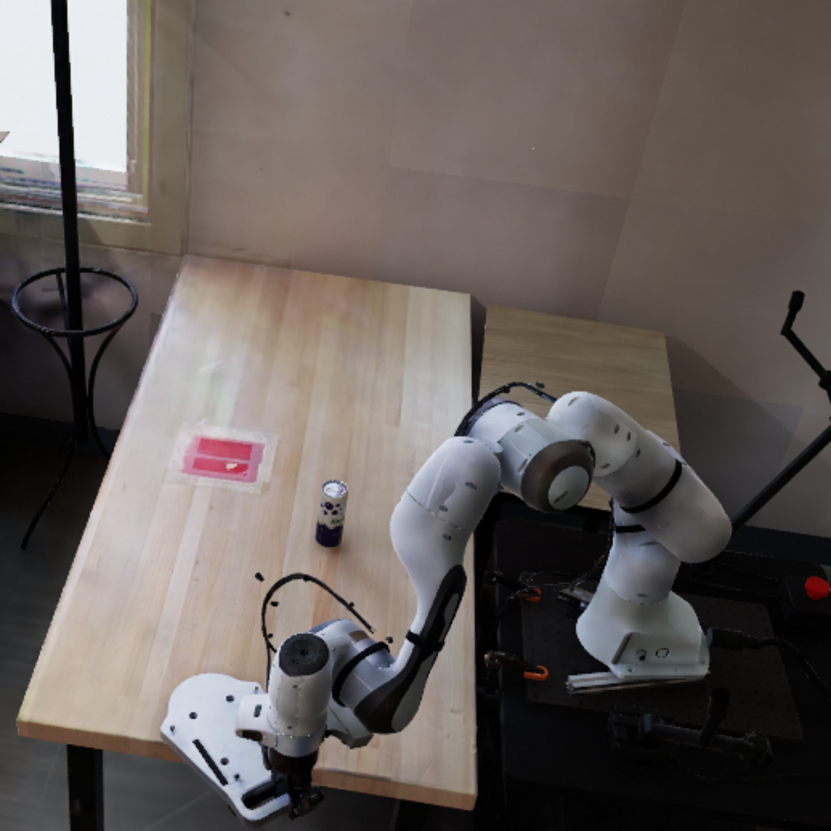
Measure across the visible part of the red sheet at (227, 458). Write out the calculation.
Actual span ≈ 21.0 cm
Edge pixels: (173, 450), (272, 465)
Span in the image = √((272 - 173)² + (465 - 450)²) = 100 px
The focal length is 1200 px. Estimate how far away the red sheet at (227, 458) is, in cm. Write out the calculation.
Depth = focal length · actual span / span in the image = 1200 · 21.0 / 100 = 252.0 cm
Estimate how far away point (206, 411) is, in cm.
263.2
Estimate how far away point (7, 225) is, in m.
3.182
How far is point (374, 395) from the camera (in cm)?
272.5
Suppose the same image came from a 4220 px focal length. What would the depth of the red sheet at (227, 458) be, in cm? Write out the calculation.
Depth = focal length · actual span / span in the image = 4220 · 21.0 / 100 = 886.2 cm
